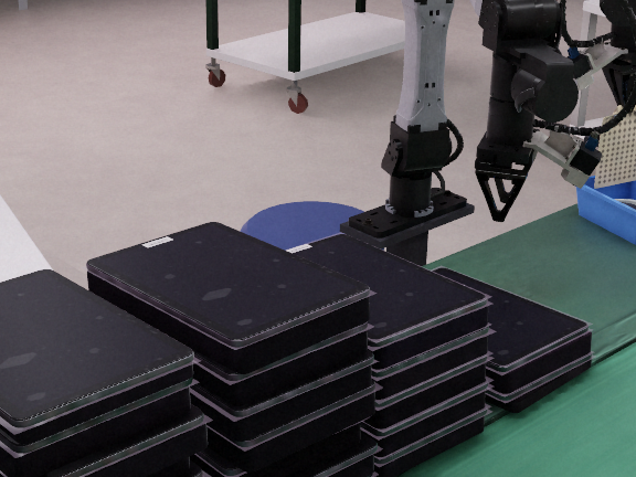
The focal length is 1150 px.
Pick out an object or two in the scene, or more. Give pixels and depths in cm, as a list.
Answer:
- black slab (415, 420): 113.9 cm

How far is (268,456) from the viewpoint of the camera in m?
0.997

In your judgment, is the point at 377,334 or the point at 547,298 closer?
the point at 377,334

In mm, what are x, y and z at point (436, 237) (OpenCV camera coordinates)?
(363, -2, 3503)

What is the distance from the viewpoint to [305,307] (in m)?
0.999

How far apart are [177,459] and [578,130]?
71.3 cm

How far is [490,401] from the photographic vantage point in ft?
4.177

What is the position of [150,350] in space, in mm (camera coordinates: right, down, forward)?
(-133, 89, 921)

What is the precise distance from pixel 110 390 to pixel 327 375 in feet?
0.722

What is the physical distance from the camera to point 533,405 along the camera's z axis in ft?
4.201

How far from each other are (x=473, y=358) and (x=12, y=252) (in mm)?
1028

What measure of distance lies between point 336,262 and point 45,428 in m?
0.486

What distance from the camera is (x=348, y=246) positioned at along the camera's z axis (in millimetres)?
1302

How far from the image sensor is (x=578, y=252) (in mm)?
1676

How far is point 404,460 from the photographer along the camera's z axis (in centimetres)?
114.9

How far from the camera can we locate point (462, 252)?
168.6 cm

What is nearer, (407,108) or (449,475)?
(449,475)

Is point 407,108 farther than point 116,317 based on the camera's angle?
Yes
